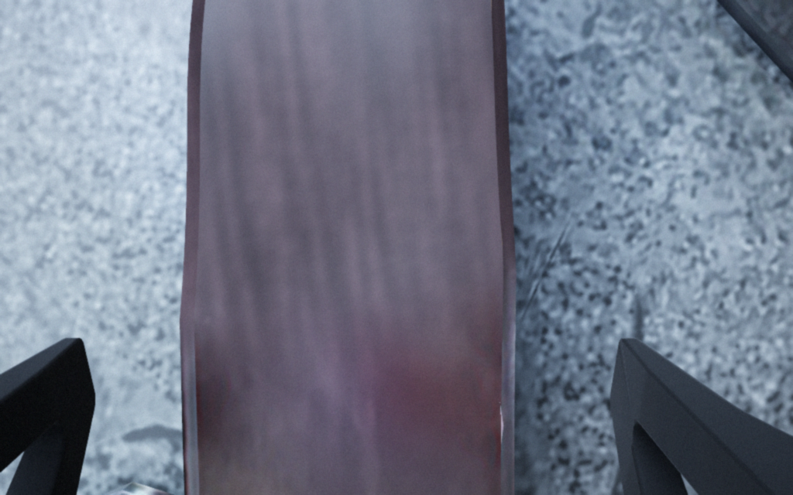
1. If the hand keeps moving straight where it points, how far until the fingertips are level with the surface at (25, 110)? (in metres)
0.117 metres
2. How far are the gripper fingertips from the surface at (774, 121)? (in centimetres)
16.2 centimetres
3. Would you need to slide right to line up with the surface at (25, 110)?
no
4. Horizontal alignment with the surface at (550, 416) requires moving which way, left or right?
right
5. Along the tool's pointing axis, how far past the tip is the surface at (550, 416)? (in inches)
2.8 inches
